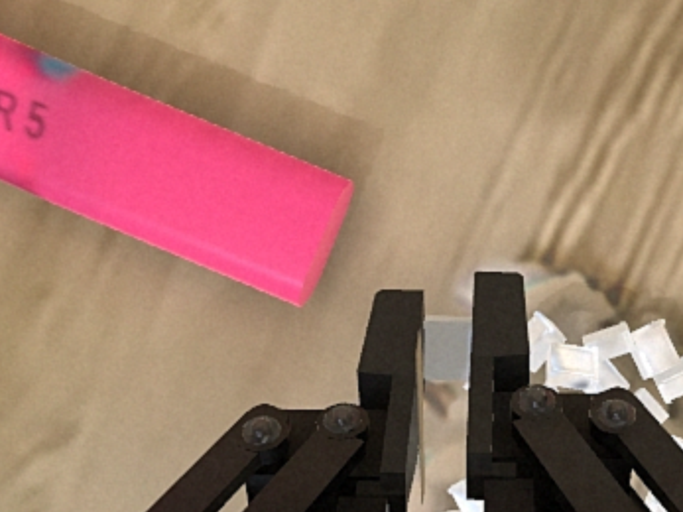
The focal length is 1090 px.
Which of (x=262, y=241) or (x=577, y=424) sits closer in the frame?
(x=577, y=424)

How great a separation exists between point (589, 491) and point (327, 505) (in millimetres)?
36

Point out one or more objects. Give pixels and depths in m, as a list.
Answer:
- pink highlighter [229, 193]: 0.209 m

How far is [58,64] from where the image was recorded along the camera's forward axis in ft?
0.717

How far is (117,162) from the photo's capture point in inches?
8.37

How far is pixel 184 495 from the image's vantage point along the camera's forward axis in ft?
0.443

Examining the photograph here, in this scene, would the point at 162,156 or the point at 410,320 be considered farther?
the point at 162,156

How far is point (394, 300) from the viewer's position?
0.536ft

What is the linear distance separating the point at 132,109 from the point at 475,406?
0.342ft

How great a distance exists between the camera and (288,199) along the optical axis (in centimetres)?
20.6

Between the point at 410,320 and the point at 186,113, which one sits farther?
the point at 186,113

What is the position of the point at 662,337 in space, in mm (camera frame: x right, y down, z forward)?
(61, 16, 204)

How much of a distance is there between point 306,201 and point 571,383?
0.195 feet

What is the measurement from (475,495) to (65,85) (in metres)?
0.122

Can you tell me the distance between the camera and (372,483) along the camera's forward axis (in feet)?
0.451

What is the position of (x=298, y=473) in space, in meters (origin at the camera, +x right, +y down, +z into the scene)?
(-0.005, 0.026, 0.136)

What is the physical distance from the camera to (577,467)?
0.128m

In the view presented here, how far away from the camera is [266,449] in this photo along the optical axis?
14.0cm
